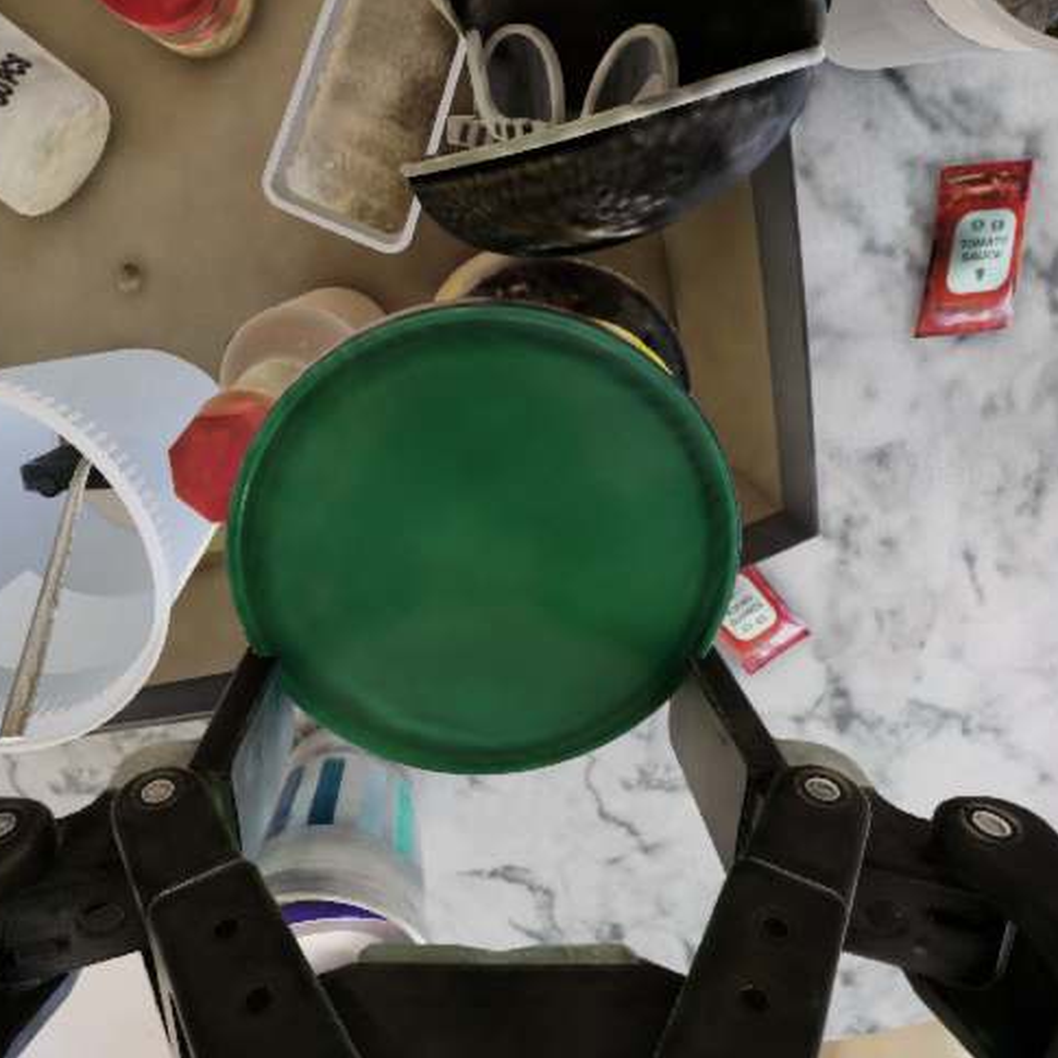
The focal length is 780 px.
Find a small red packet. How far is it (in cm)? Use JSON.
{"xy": [989, 291], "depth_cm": 31.9}
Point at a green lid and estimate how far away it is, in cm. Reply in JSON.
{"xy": [385, 550], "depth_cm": 13.3}
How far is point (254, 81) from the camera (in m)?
0.297
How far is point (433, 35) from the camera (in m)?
0.291
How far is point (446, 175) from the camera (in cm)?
19.4
